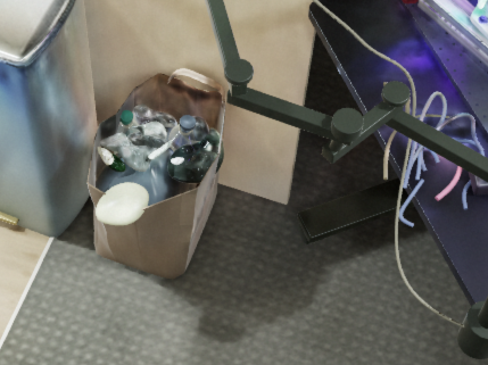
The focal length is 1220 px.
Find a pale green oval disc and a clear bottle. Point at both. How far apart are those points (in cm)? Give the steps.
Pale green oval disc: pixel (123, 210), depth ≈ 233.5 cm
Clear bottle: pixel (181, 140), depth ≈ 250.4 cm
Offset across the image ≈ 17.9 cm
Depth offset = 250.4 - 233.5 = 16.9 cm
Distance = sqrt(offset across the image^2 + depth offset^2) = sqrt(17.9^2 + 16.9^2) = 24.6 cm
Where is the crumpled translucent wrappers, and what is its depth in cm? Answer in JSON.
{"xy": [139, 157], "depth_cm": 245.5}
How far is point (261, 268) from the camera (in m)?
2.700
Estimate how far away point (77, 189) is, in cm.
270.1
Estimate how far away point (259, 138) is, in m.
2.590
